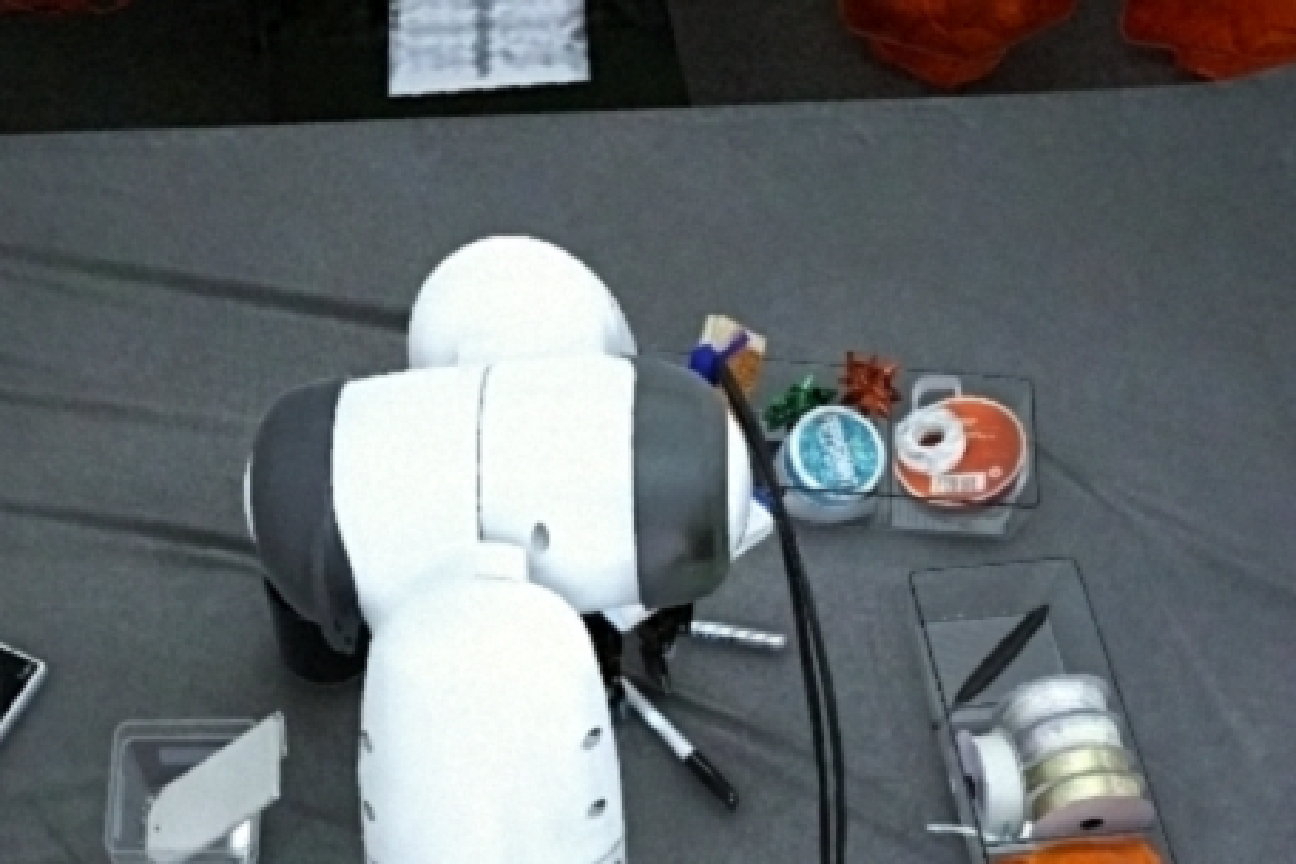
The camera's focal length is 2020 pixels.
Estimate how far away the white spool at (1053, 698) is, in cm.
139.8
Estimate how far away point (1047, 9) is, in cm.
270.4
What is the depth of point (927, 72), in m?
2.877
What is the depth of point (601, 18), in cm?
232.1
